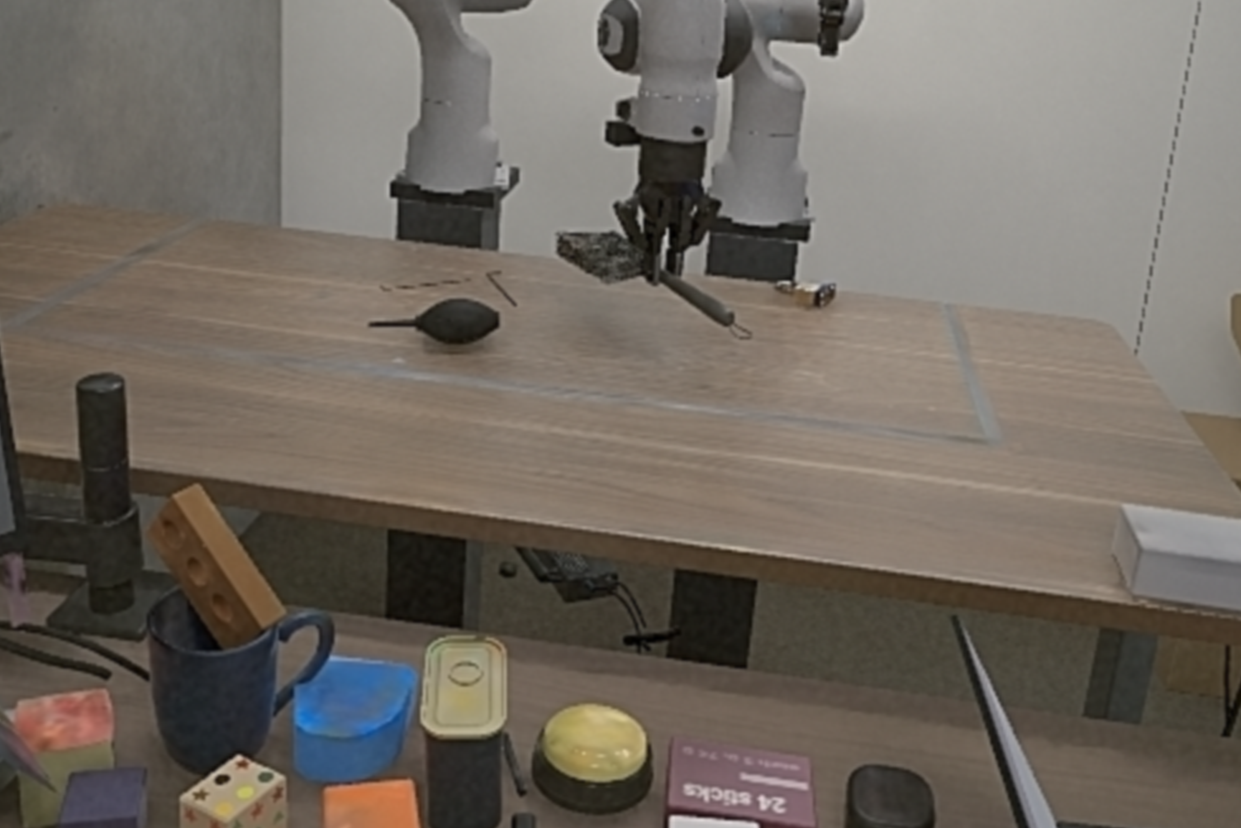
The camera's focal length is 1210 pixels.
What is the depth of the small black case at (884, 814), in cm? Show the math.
Actual size ≈ 5.9 cm
Edge pixels: (843, 809), (936, 821)
Size in pixels = √((936 - 843)² + (821 - 809)²) = 94 px
Depth = focal length · actual size / size in pixels = 1210 · 5.9 / 94 = 75.9 cm
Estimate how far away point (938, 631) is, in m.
2.431
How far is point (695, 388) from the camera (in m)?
1.272
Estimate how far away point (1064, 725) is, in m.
0.931
